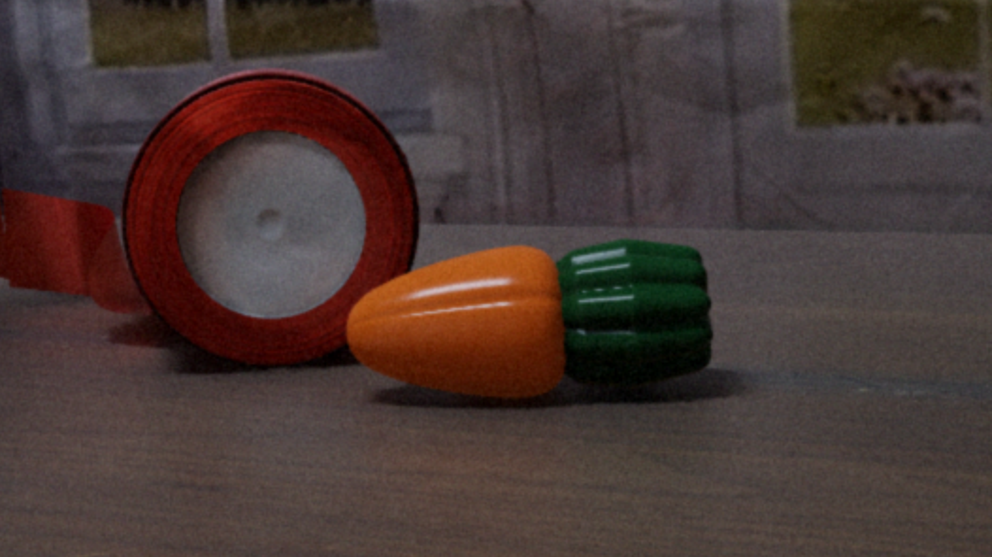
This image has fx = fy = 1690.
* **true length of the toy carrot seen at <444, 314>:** 92 millimetres
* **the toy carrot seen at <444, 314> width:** 39 millimetres
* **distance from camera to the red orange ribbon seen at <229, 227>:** 481 millimetres
